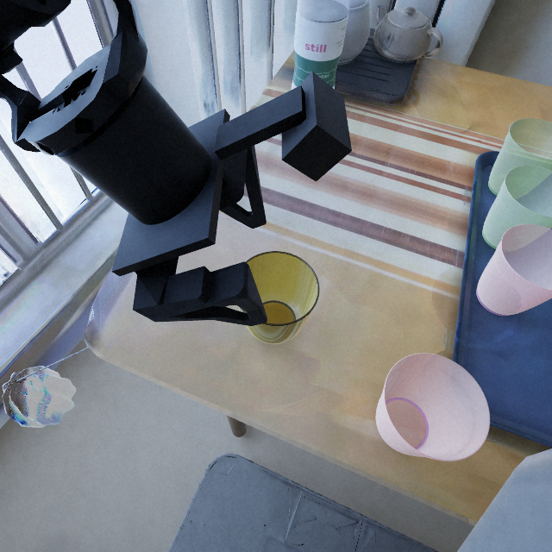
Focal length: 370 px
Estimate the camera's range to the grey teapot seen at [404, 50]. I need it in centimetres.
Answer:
approx. 58.3 cm
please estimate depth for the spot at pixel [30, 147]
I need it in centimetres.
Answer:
approx. 17.4 cm
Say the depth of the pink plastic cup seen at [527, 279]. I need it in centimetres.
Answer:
approx. 38.4 cm
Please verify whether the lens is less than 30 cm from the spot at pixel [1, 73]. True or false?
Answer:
true
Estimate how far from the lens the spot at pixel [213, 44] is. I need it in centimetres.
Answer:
approx. 85.4 cm
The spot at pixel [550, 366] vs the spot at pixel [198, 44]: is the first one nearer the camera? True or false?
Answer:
true
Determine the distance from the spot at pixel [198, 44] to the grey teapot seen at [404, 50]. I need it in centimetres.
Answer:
approx. 51.0 cm
